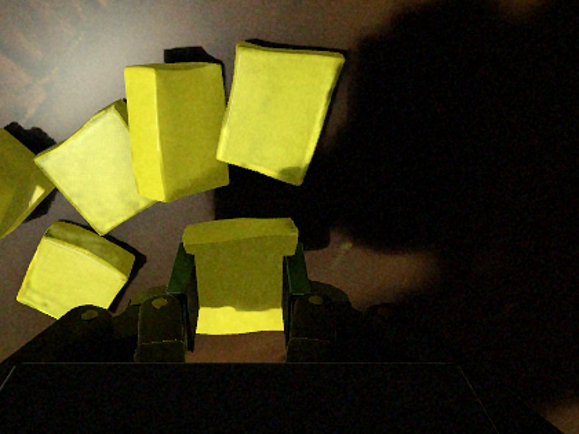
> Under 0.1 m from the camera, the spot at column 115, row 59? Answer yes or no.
No.
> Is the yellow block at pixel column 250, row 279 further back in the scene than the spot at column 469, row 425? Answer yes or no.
Yes.
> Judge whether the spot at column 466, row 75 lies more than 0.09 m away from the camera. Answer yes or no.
Yes.
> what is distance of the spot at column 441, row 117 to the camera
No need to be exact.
Roughly 0.21 m.
